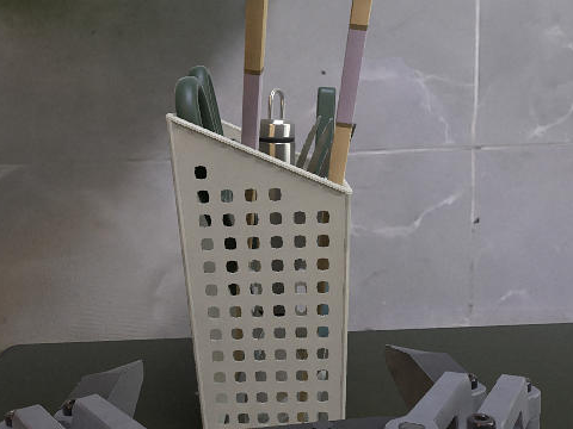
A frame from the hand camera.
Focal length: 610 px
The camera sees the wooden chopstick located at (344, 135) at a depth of twenty-four centimetres.
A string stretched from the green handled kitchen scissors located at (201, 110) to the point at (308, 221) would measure seven centimetres.
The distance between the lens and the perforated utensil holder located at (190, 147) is twenty-five centimetres.
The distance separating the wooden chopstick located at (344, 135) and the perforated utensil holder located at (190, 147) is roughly six centimetres.
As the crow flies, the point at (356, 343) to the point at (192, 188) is twenty-four centimetres.
